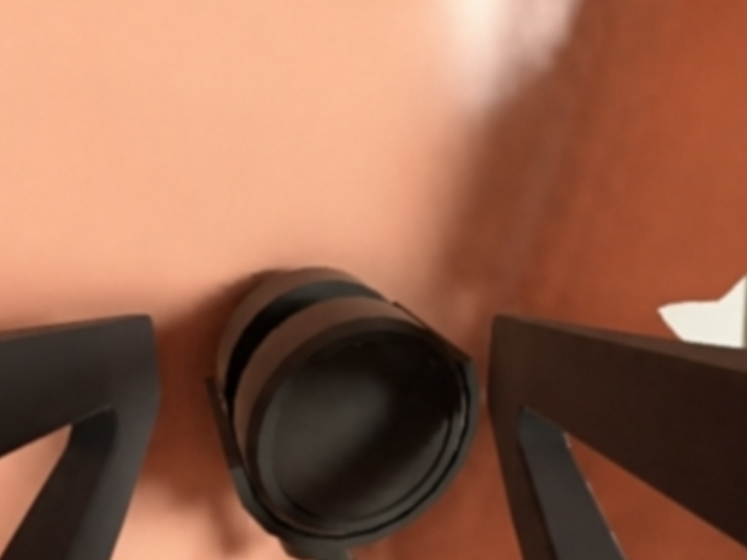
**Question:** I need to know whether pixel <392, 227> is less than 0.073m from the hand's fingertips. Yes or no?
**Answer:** Yes.

